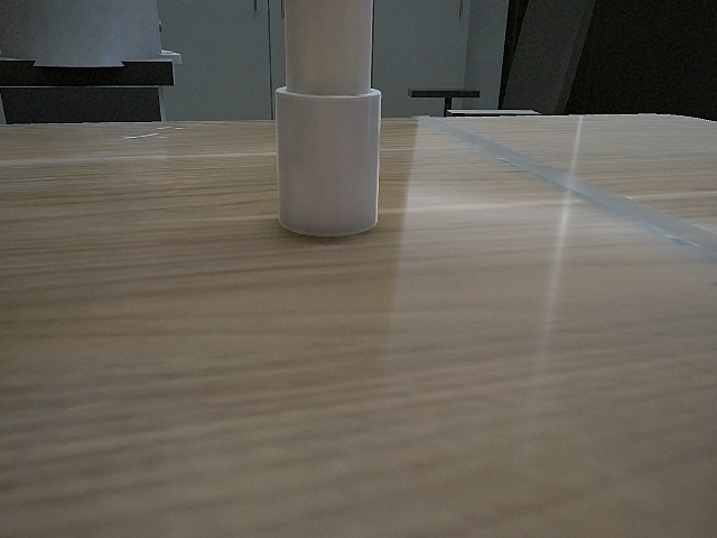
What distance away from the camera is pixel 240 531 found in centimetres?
8.5

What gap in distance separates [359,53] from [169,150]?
0.543ft

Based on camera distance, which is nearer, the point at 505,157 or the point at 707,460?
the point at 707,460

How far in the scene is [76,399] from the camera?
113mm

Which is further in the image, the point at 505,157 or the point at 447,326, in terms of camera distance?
the point at 505,157

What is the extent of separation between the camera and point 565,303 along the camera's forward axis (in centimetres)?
15.5

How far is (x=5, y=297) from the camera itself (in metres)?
0.152

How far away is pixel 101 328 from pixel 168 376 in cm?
2.8

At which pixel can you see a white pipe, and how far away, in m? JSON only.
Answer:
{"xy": [333, 128], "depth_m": 0.185}

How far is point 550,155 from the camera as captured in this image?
0.328 metres

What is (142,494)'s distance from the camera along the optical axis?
0.091 metres

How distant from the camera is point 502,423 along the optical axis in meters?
0.108

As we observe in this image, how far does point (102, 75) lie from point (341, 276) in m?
0.532

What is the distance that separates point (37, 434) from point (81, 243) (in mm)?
97

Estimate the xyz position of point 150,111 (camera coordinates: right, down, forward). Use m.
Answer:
(-0.207, -0.157, 0.616)

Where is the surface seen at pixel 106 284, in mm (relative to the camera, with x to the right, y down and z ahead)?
(-65, 4, 161)

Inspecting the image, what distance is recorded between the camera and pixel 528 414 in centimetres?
11.1

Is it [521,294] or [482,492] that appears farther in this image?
[521,294]
